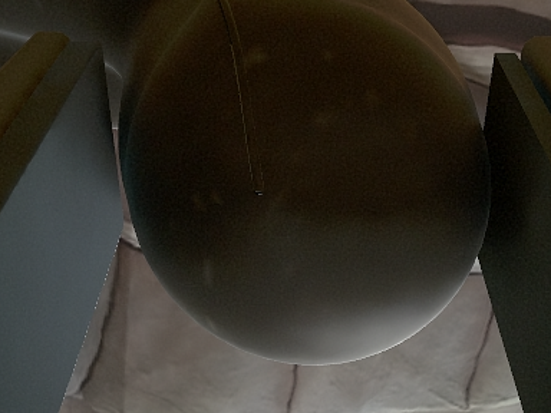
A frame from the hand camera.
distance the spot at pixel (325, 264) to the spot at pixel (85, 141) (centimeters) = 3
the spot at pixel (401, 350) or the spot at pixel (33, 284) in front = spot at pixel (33, 284)
the spot at pixel (271, 200) z distance from camera (centimeters) = 6
the spot at pixel (85, 141) camera depth (centimeters) = 7
